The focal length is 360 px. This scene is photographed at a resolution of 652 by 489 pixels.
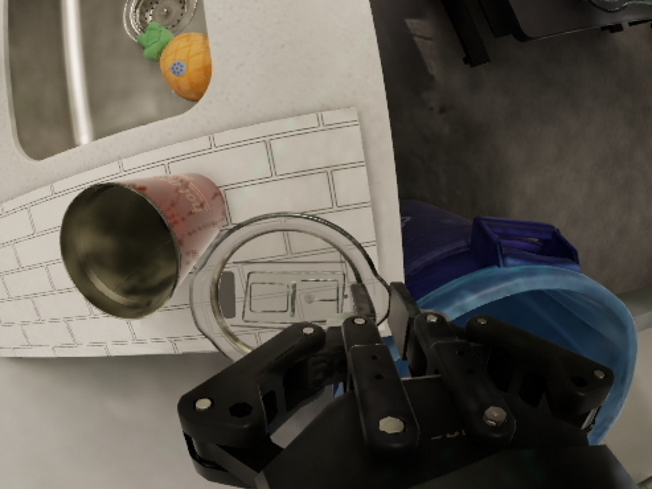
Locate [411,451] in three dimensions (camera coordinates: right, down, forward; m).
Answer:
(0.019, 0.044, 0.067)

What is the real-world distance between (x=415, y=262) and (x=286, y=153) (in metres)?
0.302

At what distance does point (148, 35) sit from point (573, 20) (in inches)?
21.00

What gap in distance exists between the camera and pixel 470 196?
120.9 cm

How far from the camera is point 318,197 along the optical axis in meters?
0.324

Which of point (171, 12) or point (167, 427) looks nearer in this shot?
point (171, 12)

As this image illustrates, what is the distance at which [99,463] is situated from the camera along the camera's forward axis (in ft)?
1.353

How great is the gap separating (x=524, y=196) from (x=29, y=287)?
1.424 meters

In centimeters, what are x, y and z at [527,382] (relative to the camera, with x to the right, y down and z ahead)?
(7.2, 4.8, 10.9)

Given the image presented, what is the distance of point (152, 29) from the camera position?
1.281ft

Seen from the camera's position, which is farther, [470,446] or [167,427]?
[167,427]

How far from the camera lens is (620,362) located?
0.447m

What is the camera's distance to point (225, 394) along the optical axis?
3.34 inches

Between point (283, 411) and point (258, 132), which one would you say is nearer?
point (283, 411)

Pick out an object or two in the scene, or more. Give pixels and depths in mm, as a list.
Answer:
- sink drain strainer [154,3]: 417 mm
- red tumbler [117,259]: 243 mm

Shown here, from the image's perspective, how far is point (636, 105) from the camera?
1083mm

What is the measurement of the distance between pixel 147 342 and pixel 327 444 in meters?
0.364

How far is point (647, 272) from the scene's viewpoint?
130.2 cm
